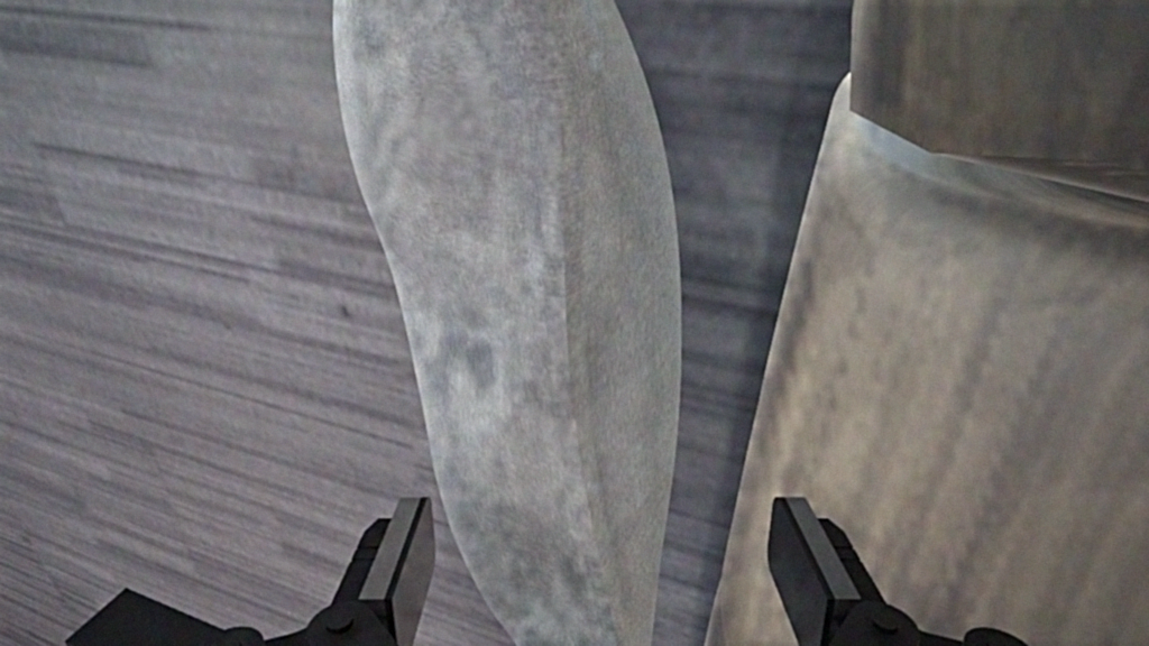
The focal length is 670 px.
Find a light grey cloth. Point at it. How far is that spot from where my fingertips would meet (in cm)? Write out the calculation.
Where the fingertips would meet: pixel (601, 512), depth ≈ 17.6 cm
Light grey cloth: pixel (509, 360), depth ≈ 21.4 cm
Forward = object depth - fingertip depth = 21.4 - 17.6 = 3.8 cm
Right of the fingertips ≈ -2.8 cm
Down from the fingertips ≈ -3.8 cm
Total distance = √(forward² + right² + down²) = √(3.8² + (-2.8)² + (-3.8)²) = 6.1 cm
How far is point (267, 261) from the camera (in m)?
0.75
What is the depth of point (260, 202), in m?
0.71
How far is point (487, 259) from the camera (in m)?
0.20
